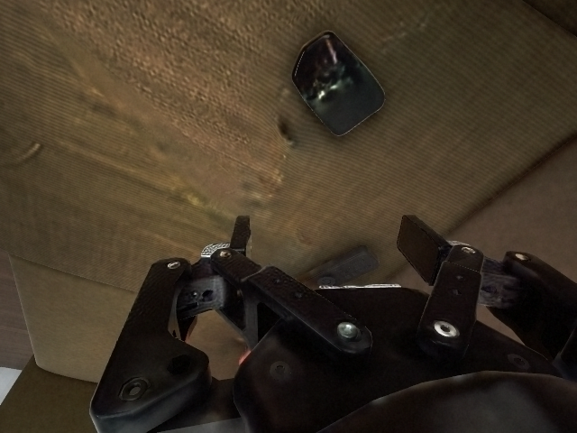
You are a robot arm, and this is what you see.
<question>depth of the point at x=471, y=89</question>
<answer>24.2 centimetres</answer>
<question>So how far away from us is the point at x=559, y=179 in this picture?</question>
<answer>26.3 centimetres</answer>
<question>What's the distance to the point at x=321, y=260 from the camera position?</question>
<answer>40.0 centimetres</answer>
<question>The point at x=92, y=150 and the point at x=331, y=379: which one is nearer to the camera?</question>
<answer>The point at x=331, y=379</answer>
<question>From this vantage point, how far off is the point at x=313, y=70?</question>
<answer>21.7 centimetres</answer>
<question>Quick one: depth of the point at x=267, y=362?</question>
<answer>7.0 centimetres</answer>
